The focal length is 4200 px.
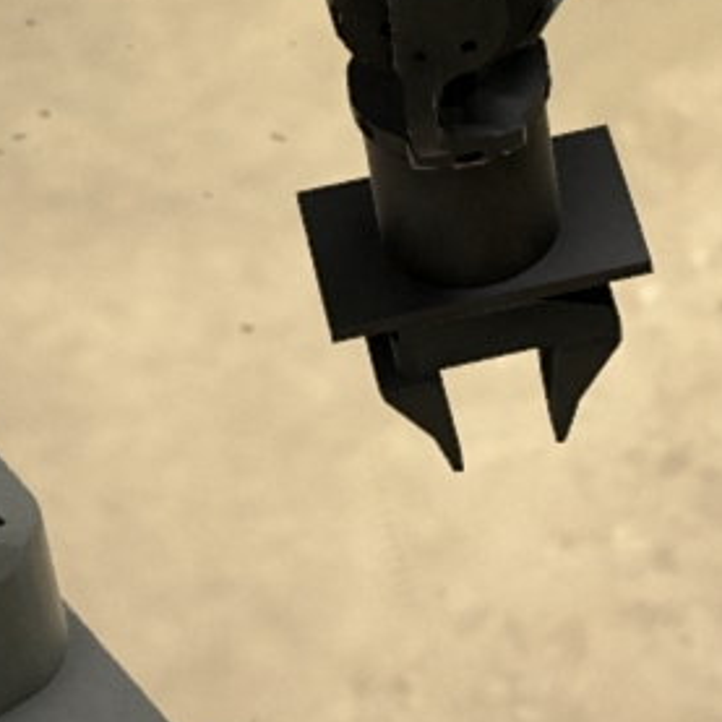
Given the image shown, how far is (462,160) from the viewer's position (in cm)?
124.9

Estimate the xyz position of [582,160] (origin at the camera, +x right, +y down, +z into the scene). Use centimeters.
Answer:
(7.0, -6.4, 133.3)

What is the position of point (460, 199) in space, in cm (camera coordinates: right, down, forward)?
(3.0, -4.9, 127.1)

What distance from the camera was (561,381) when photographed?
1.339m

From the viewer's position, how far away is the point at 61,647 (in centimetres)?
220.5

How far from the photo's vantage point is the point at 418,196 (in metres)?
1.274

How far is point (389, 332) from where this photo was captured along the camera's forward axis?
1.316 metres

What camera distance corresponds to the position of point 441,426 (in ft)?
4.408

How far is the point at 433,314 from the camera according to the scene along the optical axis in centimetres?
129.7

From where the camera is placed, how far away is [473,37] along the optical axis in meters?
1.214

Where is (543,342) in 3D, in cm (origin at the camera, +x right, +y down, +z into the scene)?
(5.7, -0.6, 131.5)

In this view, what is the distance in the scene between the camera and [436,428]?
52.94 inches
